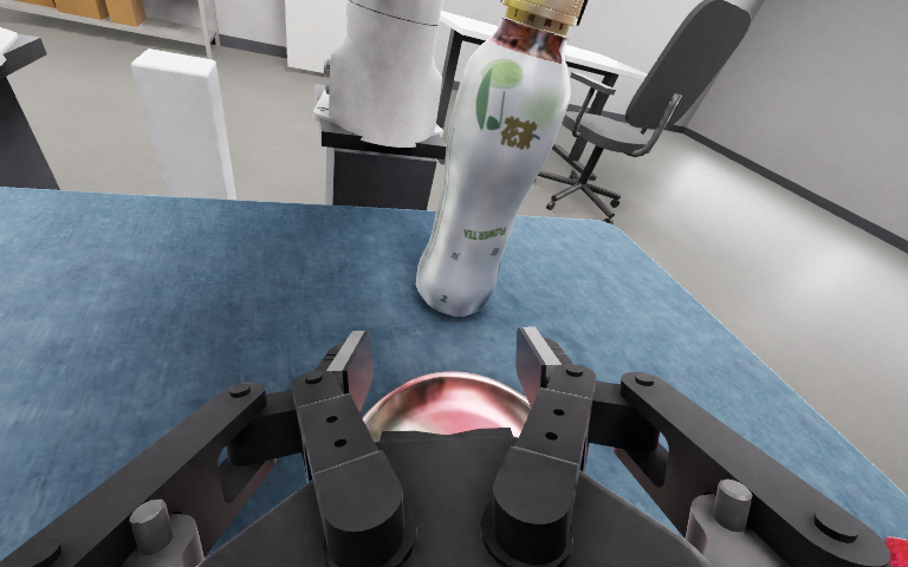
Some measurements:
### Right or left: which way to slide the gripper toward the white bottle at <464, 251>?
Right

### How far ahead of the fingertips is the white bottle at <464, 251>, measured along the gripper's pointing direction?
4.1 inches

### How far is the white bottle at <464, 251> displaced vertically from the end effector's aim, in the end effector frame?
Up by 1.0 inches

### Before grasping the point at <41, 240>, does the gripper need to go left? (Y/N)
Y

### how far is the point at <41, 240> in front of gripper along the direction its pointing
4.6 inches

### Which way is the point at <618, 340> from the fingertips, left or right, and how far?
Right by 5.9 inches

### How far to the side of the end effector does the point at <324, 207> lie?
Left by 4.6 inches

### tcp to the point at <618, 340> along the approach axis, how far
5.8 inches

